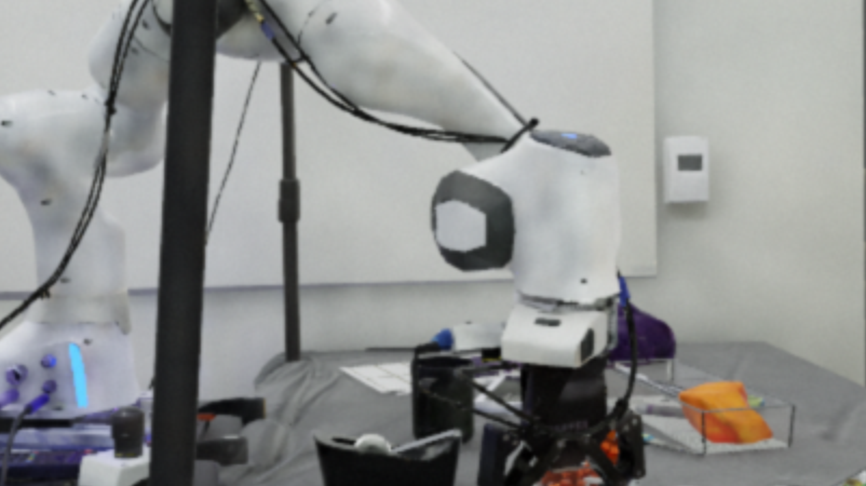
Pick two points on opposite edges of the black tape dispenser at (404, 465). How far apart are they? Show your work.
Physical span: about 14.8 cm
Edges: (320, 468), (457, 464)
Apparent span = sqrt((457 - 320)^2 + (468 - 464)^2) = 137 px
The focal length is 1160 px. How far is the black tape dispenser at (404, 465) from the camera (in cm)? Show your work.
Depth = focal length * physical span / apparent span = 1160 * 14.8 / 137 = 125.3 cm
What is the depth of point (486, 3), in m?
2.177
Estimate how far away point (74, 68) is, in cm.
217.2
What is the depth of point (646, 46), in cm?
218.3
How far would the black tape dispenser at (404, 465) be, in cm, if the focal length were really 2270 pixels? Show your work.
Depth = focal length * physical span / apparent span = 2270 * 14.8 / 137 = 245.2 cm
